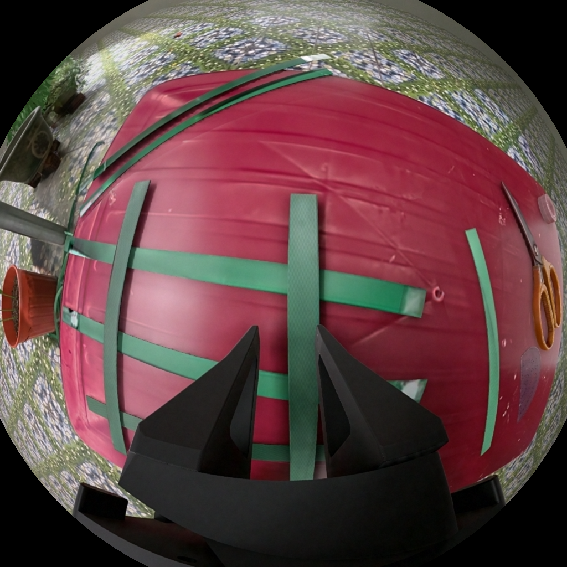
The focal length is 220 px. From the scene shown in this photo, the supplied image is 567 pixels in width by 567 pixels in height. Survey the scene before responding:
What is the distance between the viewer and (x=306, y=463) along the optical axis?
0.346 feet

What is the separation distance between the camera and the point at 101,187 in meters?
0.132

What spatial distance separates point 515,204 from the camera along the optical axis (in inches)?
4.81

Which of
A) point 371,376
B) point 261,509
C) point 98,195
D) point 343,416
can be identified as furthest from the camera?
point 98,195

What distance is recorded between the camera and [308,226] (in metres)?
0.119

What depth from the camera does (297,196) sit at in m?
0.121

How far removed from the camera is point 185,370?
0.388ft

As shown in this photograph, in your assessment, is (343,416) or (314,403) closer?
(343,416)

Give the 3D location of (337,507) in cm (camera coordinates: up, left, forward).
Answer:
(-4.1, -1.0, 2.3)

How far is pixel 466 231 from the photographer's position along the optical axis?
12.5 centimetres

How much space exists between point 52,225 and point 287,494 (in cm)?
120.7

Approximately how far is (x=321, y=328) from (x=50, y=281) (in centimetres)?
117.8

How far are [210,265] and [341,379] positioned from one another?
0.097 metres

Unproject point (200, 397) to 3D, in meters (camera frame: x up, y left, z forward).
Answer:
(-0.030, 0.022, 0.049)

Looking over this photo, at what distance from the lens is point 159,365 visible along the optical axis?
0.119 m

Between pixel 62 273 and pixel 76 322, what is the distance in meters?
0.937

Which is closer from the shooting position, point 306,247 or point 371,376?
point 371,376

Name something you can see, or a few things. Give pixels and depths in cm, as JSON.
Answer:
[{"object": "orange handled scissors", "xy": [518, 214], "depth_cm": 12.1}, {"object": "orange plant pot", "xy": [40, 307], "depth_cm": 47.7}, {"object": "green strip", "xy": [304, 218], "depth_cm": 12.0}]
